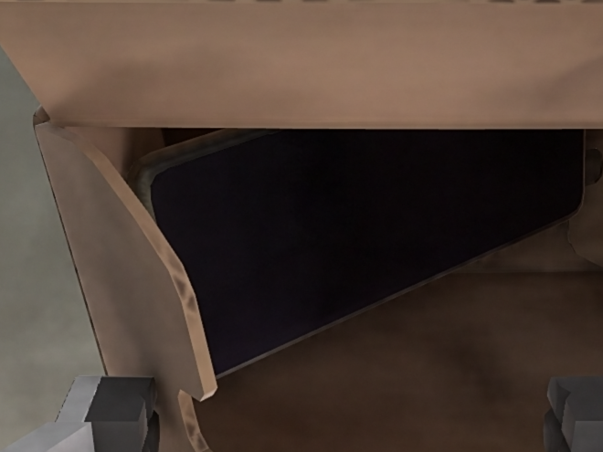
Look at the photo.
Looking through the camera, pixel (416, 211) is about 28.9 centimeters away.
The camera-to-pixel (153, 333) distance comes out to 16.1 centimeters.
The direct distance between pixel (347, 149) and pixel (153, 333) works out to 12.3 centimeters.
